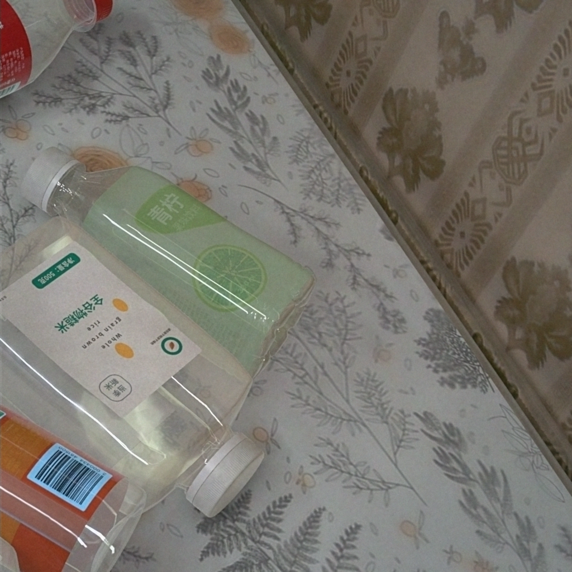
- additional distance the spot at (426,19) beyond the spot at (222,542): 15.5cm
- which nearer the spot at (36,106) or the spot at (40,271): The spot at (40,271)
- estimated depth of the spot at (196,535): 62.1cm
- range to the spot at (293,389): 69.2cm
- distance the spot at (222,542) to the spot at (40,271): 15.6cm
